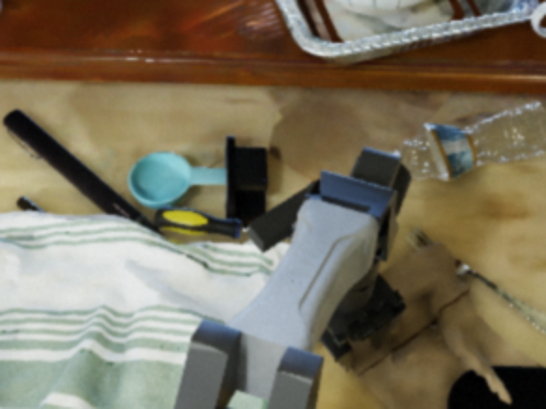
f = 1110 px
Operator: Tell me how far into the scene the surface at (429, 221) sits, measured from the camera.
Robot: 1.26 meters.
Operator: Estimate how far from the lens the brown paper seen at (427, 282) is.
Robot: Around 1.19 meters.
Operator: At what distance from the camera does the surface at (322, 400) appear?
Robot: It's about 1.14 meters away.
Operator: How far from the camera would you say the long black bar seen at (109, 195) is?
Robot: That's 1.28 meters.
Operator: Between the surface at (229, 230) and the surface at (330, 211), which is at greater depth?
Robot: The surface at (229, 230).
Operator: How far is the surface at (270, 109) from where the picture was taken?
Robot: 1.36 meters from the camera.
